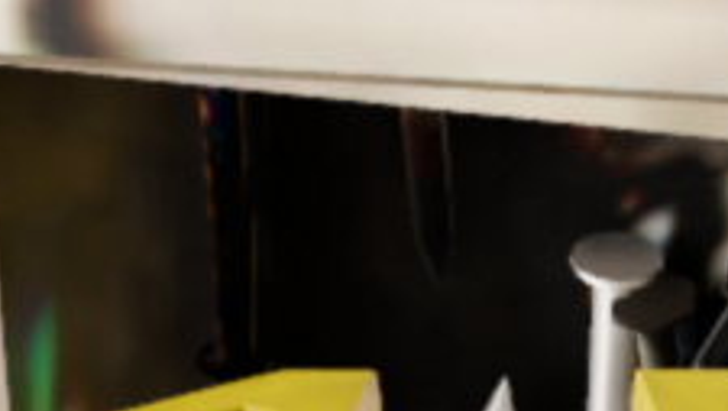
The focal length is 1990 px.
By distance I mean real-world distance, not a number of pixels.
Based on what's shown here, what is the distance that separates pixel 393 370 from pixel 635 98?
4.6 cm

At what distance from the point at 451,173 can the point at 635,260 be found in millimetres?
12

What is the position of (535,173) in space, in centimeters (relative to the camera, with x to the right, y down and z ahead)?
(1.0, -0.2, 11.3)

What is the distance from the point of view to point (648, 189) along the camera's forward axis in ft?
0.37

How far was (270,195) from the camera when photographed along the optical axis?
0.12m

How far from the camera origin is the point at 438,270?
0.385 feet

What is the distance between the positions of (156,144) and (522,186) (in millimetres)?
21

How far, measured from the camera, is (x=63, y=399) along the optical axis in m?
0.11

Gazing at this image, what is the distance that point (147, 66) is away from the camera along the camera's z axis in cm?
8.7

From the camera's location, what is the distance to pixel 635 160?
0.367 feet

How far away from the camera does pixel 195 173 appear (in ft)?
0.41

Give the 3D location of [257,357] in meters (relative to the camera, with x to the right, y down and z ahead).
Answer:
(-0.007, 0.009, 0.125)

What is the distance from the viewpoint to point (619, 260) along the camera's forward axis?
111 mm

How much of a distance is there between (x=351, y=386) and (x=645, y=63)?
2.3 cm

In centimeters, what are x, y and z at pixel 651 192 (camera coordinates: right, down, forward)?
(1.6, -0.1, 11.3)

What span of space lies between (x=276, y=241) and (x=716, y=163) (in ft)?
0.09

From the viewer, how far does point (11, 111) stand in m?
0.09

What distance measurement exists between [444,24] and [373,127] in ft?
0.10
